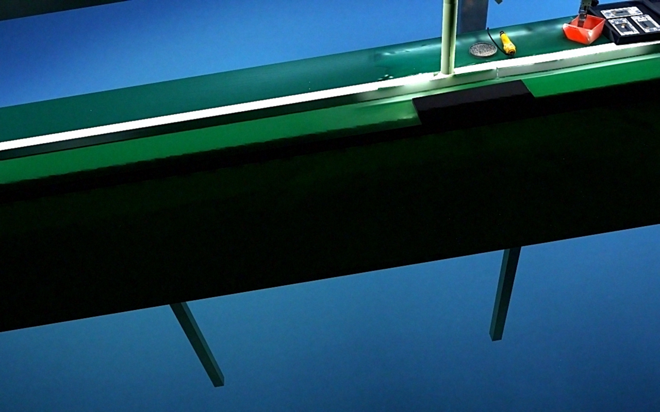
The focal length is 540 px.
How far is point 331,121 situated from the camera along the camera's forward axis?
7.543 feet

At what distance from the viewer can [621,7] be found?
8.477ft

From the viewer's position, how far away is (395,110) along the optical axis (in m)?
2.304

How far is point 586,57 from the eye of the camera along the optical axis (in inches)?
93.57

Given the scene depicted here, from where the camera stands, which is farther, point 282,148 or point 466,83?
point 466,83

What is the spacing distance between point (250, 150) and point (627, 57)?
1703mm

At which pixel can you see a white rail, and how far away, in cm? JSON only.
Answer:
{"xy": [478, 70], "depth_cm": 236.8}

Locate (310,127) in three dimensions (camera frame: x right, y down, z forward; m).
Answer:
(-0.082, -0.332, 2.287)

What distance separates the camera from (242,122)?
2368mm

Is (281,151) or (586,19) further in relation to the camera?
(586,19)

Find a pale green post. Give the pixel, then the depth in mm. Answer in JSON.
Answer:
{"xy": [450, 12], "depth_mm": 2170}

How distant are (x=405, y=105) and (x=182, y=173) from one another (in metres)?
0.974

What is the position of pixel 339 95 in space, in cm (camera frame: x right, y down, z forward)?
(3.9, -48.3, 235.2)

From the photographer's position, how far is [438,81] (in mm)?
2366

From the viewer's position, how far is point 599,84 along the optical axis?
89.80 inches

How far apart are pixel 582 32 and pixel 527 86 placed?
396mm

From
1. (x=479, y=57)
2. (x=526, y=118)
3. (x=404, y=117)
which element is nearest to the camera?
(x=526, y=118)

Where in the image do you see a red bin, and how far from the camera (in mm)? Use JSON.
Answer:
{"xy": [590, 26], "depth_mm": 2495}

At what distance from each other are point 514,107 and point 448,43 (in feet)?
1.255

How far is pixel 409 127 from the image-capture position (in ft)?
7.008
